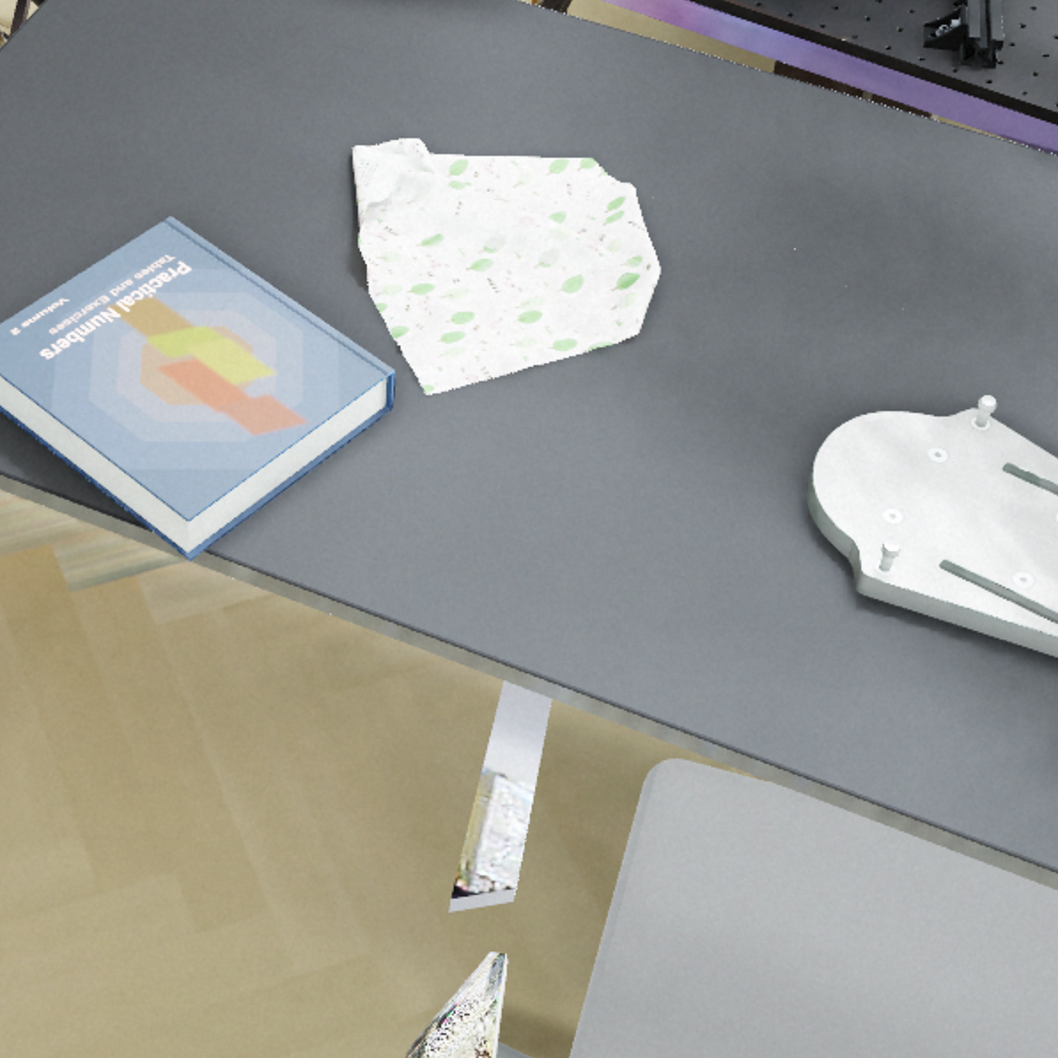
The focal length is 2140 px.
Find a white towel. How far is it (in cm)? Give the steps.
Location: (449, 241)
Edge pixels: (368, 277), (637, 203)
Span in pixels = sqrt((637 - 368)^2 + (277 - 203)^2) = 279 px
True span ≈ 23.2 cm
Depth = focal length * true span / span in pixels = 2140 * 23.2 / 279 = 177.9 cm
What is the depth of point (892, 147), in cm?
177.8
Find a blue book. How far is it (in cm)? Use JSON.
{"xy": [139, 355], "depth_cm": 154.7}
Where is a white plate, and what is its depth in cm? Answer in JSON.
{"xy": [949, 516], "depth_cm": 148.6}
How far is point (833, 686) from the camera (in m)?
1.418
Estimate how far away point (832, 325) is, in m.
1.640
